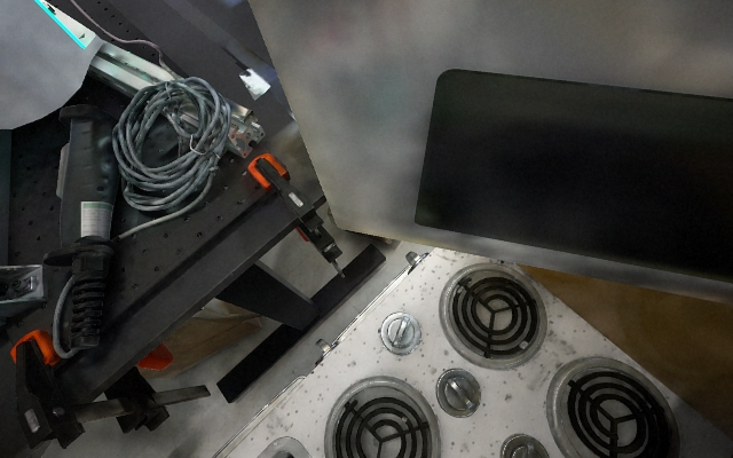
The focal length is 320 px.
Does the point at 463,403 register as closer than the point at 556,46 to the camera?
No

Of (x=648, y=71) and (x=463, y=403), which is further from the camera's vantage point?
(x=463, y=403)

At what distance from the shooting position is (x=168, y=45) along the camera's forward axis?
1.536 feet

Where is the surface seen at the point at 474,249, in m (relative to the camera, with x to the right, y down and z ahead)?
(0.069, 0.013, 0.206)

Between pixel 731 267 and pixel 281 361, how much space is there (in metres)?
0.974

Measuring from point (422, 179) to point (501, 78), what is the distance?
0.060 meters

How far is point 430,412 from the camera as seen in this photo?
1.235 feet

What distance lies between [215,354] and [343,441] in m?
0.740

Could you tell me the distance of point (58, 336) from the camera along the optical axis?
0.299 m

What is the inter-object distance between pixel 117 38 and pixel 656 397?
826mm

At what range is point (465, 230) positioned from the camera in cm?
18.1

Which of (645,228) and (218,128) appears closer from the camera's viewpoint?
(645,228)

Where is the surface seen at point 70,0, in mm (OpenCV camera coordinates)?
(-459, -354, 503)

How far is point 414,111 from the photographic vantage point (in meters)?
0.108

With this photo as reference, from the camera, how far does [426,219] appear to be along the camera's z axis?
180 millimetres

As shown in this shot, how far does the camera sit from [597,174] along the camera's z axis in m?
0.114

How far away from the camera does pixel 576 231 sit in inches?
6.04

